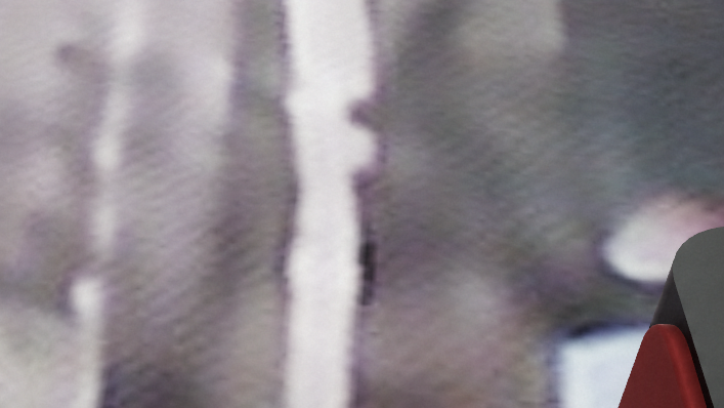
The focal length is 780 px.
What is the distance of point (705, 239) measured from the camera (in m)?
0.113

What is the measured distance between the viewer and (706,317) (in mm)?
101

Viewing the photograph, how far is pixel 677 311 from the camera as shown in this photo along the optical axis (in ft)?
0.343

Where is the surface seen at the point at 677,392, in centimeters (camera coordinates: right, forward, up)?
(3.9, 9.6, -2.3)

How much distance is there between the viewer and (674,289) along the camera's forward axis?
10.6 centimetres

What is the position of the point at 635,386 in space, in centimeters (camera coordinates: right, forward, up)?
(4.0, 11.3, -2.7)

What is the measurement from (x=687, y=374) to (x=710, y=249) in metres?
0.023

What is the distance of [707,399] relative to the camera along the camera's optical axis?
0.093 meters

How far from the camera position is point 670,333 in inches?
4.02

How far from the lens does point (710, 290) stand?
10.5 centimetres

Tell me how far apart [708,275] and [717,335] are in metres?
0.011

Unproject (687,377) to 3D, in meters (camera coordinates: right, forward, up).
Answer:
(0.040, 0.096, -0.021)

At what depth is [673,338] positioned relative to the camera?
101 millimetres

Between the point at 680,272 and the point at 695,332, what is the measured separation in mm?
11

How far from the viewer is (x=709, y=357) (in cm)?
9.6
